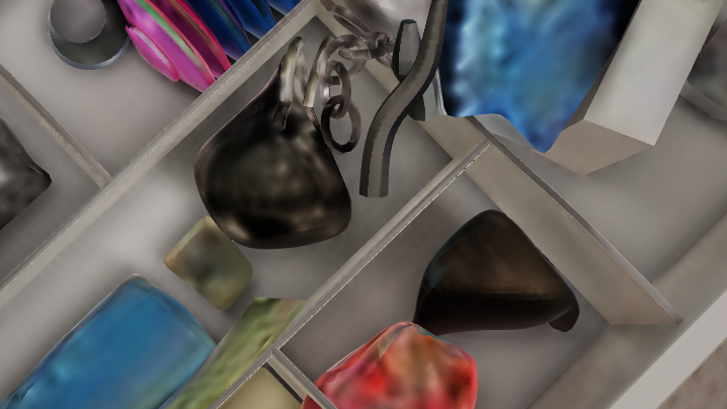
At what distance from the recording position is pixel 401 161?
15.64 inches

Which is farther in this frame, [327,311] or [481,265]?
[327,311]

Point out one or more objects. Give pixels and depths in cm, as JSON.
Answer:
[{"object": "chain", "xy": [354, 26], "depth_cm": 36.7}]

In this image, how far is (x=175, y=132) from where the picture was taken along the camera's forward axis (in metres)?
0.363

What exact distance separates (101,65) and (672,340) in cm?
12.9

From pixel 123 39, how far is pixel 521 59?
8.8cm

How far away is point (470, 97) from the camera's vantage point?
1.137 ft

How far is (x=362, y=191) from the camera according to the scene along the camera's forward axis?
344mm

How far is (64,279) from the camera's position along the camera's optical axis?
0.387m

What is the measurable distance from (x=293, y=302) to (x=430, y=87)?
4.9 cm

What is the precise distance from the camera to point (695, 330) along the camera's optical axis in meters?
0.346

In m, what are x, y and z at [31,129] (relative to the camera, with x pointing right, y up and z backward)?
(-0.069, 0.016, -0.388)

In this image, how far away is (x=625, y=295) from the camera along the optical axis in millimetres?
367

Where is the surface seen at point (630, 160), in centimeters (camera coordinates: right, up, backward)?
(5.7, 0.9, -40.4)

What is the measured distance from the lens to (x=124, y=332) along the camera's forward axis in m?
0.367

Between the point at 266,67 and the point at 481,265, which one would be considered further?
the point at 266,67

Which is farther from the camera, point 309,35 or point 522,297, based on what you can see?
point 309,35

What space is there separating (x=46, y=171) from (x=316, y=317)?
0.209ft
